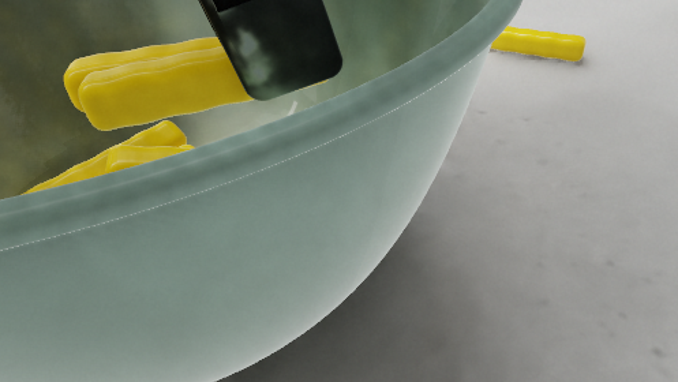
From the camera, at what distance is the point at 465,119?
20.7 centimetres

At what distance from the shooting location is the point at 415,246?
6.02 inches

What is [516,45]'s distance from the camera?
0.248m

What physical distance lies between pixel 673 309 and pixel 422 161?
10.1 cm

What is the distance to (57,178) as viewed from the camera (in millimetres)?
147

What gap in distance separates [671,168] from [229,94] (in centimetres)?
15.7

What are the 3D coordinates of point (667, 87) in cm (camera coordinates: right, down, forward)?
(15.0, -4.8, 21.4)

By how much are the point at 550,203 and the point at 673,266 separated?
3.9 centimetres

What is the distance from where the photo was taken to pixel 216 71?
10.4 centimetres

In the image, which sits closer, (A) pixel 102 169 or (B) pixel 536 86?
(A) pixel 102 169

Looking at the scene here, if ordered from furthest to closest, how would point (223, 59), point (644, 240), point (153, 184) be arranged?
point (644, 240) > point (223, 59) > point (153, 184)

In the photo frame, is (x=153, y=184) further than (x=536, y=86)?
No

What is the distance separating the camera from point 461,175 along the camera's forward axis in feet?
0.583

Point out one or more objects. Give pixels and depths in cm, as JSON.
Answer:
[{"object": "yellow toy fries", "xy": [201, 82], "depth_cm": 10.4}]

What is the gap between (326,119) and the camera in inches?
1.76

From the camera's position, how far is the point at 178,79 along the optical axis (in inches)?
4.06

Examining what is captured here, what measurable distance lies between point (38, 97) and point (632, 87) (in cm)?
23.7

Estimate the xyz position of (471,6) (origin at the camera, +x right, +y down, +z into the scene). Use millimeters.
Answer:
(29, -40, 102)
